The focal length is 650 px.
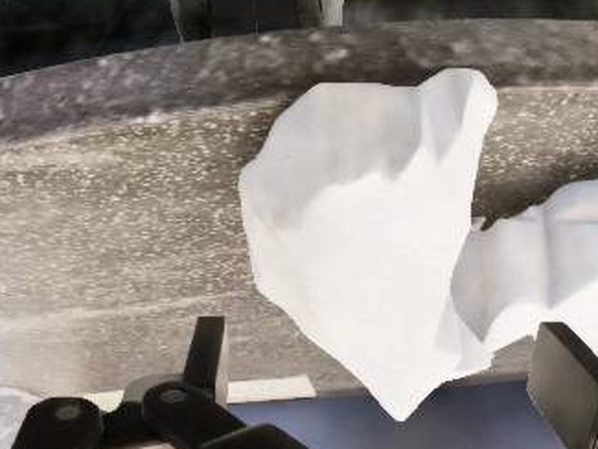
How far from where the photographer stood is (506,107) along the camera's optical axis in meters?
0.231

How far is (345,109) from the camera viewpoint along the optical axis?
0.201 meters

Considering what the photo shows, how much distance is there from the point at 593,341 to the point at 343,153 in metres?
0.140

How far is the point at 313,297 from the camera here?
7.69 inches

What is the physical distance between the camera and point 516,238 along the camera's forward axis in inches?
10.68

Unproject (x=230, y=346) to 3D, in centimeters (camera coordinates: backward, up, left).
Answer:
(-52.1, -10.0, 5.6)

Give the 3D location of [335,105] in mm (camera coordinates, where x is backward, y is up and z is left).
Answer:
(-203, 38, -12)

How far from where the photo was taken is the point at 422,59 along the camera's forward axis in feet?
0.744

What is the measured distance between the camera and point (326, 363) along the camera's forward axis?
1.985 ft

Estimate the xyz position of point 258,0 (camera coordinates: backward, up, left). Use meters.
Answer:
(-0.290, 0.104, 0.018)

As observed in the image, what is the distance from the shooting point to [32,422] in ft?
0.330

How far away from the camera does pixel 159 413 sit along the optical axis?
105mm

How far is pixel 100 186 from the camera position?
26.2cm
